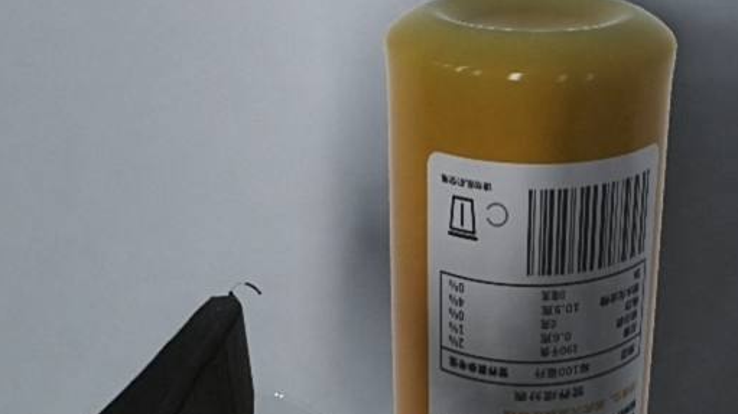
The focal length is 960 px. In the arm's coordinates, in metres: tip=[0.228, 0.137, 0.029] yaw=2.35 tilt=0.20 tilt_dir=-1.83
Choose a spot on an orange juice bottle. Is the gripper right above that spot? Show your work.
Orange juice bottle: at (552, 247)
Where the gripper would land: (507, 300)
Error right in the picture ≈ 0.007 m
Error up in the picture ≈ 0.010 m
Picture right, in the arm's axes = (cos(yaw), sin(yaw)) = (cos(2.35), sin(2.35)) = (-0.703, 0.711)
Picture up, in the arm's axes = (-sin(yaw), cos(yaw)) = (-0.711, -0.703)
Move = error right × picture right + error up × picture up = 0.007 × (-0.703, 0.711) + 0.010 × (-0.711, -0.703) = (-0.012, -0.002) m
Goal = tip + move = (0.228, 0.137) + (-0.012, -0.002) = (0.216, 0.135) m
Length of the move = √((-0.012)² + (-0.002)²) = 0.012 m
Lined up (within 0.02 m)? 0.012 < 0.02, so yes
